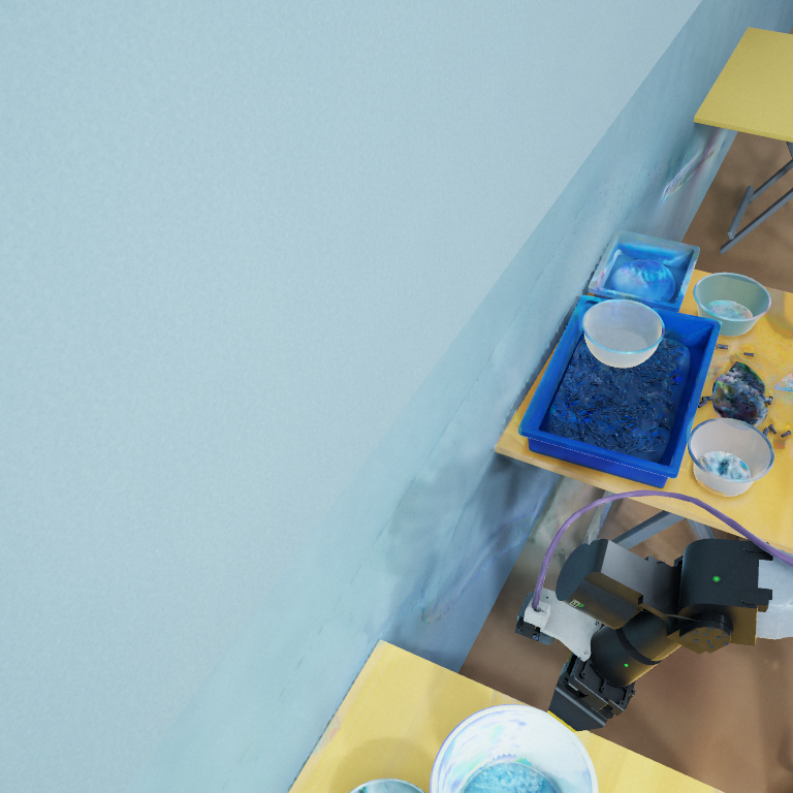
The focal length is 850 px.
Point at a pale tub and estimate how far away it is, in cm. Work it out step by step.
Location: (728, 282)
Edges: (705, 275), (754, 324)
Apparent span = √((754 - 705)² + (324 - 275)²) = 69 px
Actual span ≈ 13.3 cm
Depth = focal length · actual span / apparent span = 850 · 13.3 / 69 = 163.8 cm
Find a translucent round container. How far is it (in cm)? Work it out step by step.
Location: (750, 441)
Edges: (689, 433), (764, 475)
Apparent span = √((764 - 689)² + (475 - 433)²) = 86 px
Actual span ≈ 12.5 cm
Depth = focal length · actual span / apparent span = 850 · 12.5 / 86 = 123.5 cm
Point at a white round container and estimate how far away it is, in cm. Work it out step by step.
Location: (558, 765)
Edges: (439, 748), (585, 748)
Apparent span = 585 - 439 = 146 px
Actual span ≈ 15.3 cm
Depth = focal length · actual span / apparent span = 850 · 15.3 / 146 = 89.1 cm
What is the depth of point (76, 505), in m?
0.53
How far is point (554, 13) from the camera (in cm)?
101.6
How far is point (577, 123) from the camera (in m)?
1.24
